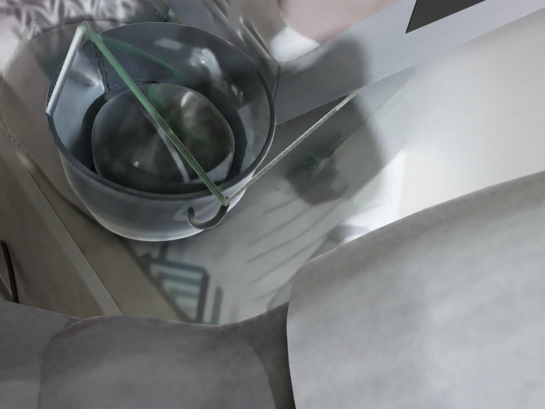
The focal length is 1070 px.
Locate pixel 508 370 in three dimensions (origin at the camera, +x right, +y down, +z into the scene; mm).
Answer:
(57, 40, 259)

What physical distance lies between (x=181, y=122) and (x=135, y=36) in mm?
61

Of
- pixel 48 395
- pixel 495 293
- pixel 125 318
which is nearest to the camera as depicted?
pixel 495 293

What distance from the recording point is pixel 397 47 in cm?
60.2

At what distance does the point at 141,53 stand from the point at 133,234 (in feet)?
0.32

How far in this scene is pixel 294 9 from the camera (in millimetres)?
510

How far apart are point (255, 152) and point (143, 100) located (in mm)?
65

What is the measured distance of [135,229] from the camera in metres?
0.53

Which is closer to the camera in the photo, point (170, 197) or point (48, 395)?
point (48, 395)

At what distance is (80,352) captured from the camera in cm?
33.1

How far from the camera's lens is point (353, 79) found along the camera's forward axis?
0.60m

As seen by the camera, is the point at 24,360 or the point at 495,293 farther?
the point at 24,360

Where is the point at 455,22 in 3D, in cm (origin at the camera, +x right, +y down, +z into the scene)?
(10.6, -10.6, 62.0)

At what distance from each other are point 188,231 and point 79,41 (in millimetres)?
109

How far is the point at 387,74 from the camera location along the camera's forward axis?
620 millimetres

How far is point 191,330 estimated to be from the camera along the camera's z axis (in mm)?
335

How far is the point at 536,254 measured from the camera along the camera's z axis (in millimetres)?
260
